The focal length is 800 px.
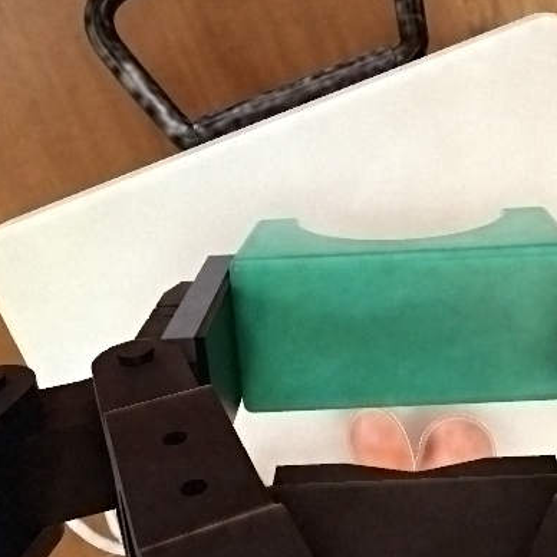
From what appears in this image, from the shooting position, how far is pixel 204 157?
0.183 m

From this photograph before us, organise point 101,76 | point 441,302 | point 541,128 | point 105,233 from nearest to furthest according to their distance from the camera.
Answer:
1. point 441,302
2. point 541,128
3. point 105,233
4. point 101,76

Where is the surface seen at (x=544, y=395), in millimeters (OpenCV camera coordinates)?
(47, 21, 138)

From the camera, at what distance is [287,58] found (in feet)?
0.893

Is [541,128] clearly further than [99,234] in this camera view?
No

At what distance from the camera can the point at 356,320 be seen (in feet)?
0.453

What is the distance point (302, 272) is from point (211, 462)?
0.191 ft

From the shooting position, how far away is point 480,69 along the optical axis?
0.168 meters

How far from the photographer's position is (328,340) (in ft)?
0.459

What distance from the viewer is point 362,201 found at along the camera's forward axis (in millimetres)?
181

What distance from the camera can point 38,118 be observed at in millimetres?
291

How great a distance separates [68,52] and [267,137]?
5.22 inches

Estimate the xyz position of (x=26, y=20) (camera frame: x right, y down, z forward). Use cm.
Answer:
(-8.6, -8.9, 28.1)

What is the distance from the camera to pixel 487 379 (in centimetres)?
13.8

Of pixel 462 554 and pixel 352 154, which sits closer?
pixel 462 554

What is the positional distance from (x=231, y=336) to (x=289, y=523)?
0.073m

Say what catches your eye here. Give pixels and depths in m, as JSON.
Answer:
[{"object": "green arch block", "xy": [396, 313], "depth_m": 0.137}]

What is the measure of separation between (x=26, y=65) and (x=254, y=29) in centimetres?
8.1
